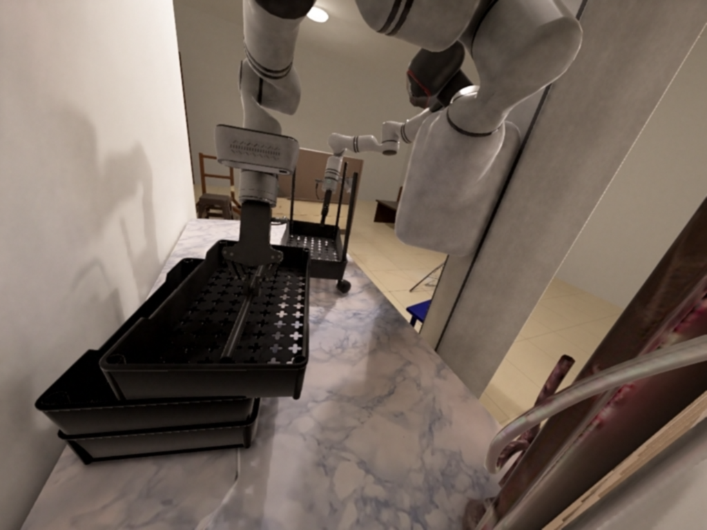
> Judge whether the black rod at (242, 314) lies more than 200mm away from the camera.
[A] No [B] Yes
B
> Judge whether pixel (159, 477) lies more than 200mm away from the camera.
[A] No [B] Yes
B
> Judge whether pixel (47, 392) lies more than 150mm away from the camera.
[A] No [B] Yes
B
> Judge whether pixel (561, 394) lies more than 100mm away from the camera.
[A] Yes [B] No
A
